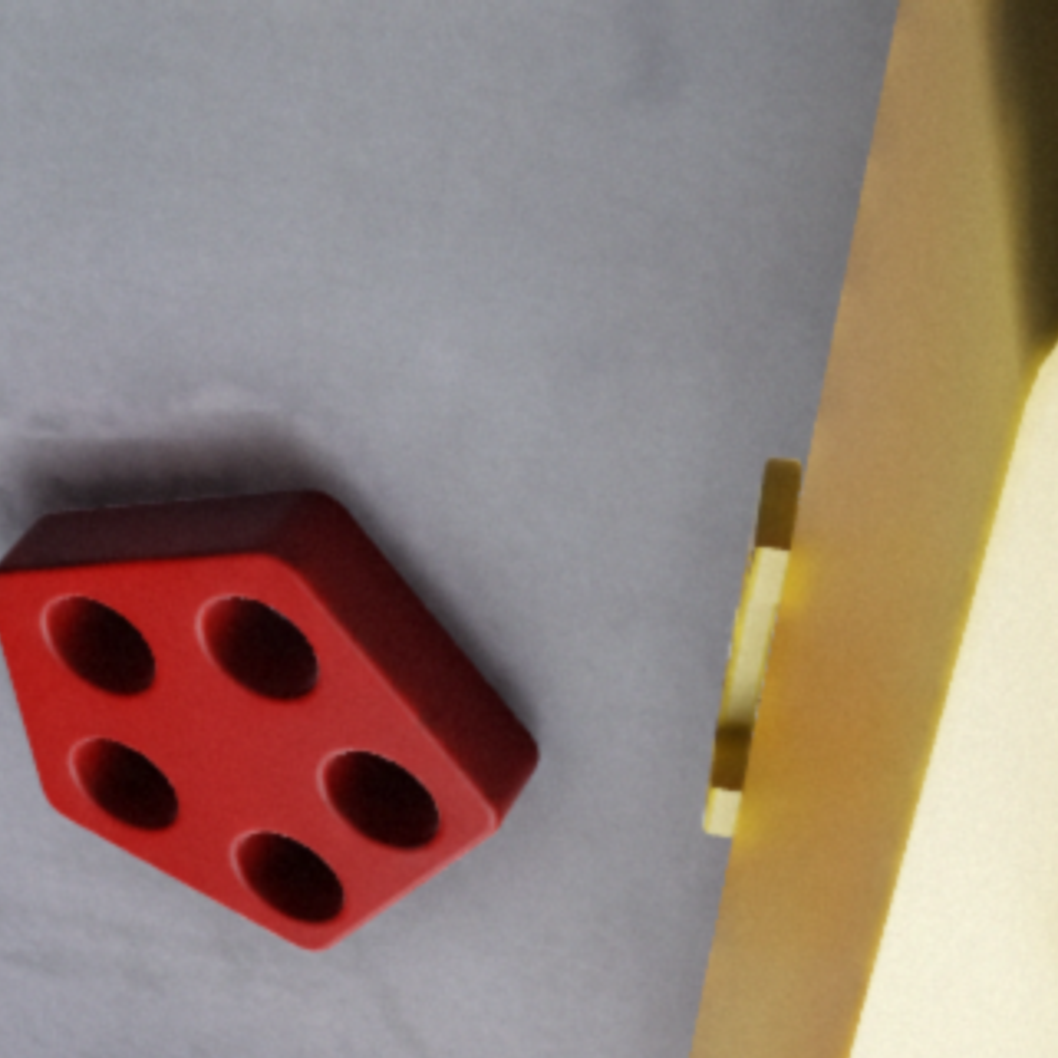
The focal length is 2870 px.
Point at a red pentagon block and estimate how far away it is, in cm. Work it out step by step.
Position in the image: (344, 822)
Edge pixels: (77, 508), (398, 900)
Size in pixels = sqrt((398 - 77)**2 + (900 - 508)**2) = 507 px
Real size ~ 4.9 cm
Depth = focal length * real size / size in pixels = 2870 * 4.9 / 507 = 27.7 cm
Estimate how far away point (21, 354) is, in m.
0.27
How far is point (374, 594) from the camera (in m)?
0.26
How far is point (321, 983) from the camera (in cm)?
31.4
